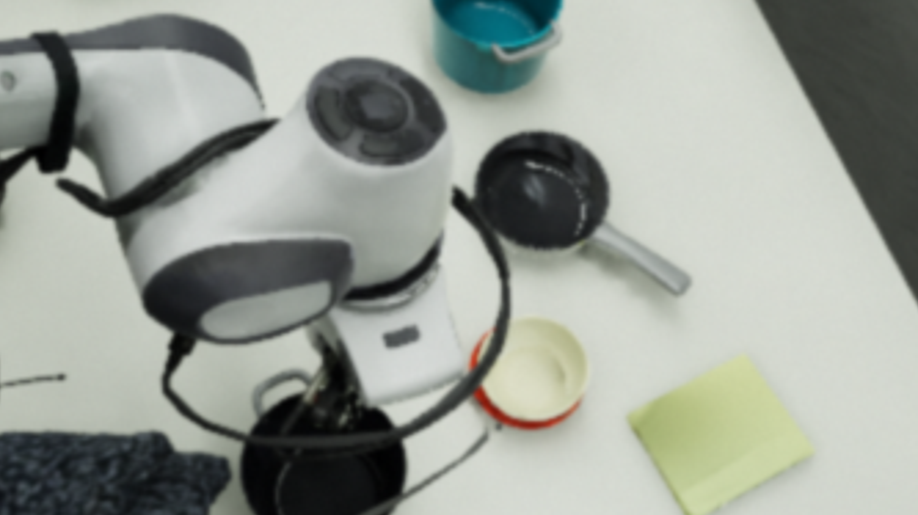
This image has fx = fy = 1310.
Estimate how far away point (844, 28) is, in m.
1.804
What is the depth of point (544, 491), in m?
1.033
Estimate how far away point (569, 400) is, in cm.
103.6
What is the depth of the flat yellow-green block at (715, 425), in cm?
105.2
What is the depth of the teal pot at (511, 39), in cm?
115.1
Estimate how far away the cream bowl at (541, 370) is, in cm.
104.3
